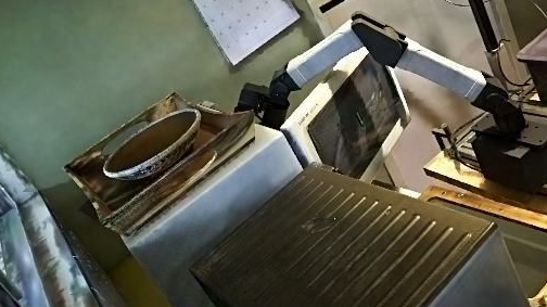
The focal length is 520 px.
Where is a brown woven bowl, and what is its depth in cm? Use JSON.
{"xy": [131, 161], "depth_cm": 124.5}
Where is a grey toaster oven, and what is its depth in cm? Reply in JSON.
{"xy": [461, 290], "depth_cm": 61.9}
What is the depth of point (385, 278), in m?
0.652
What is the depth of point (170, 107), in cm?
146.0
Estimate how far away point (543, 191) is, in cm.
122.1
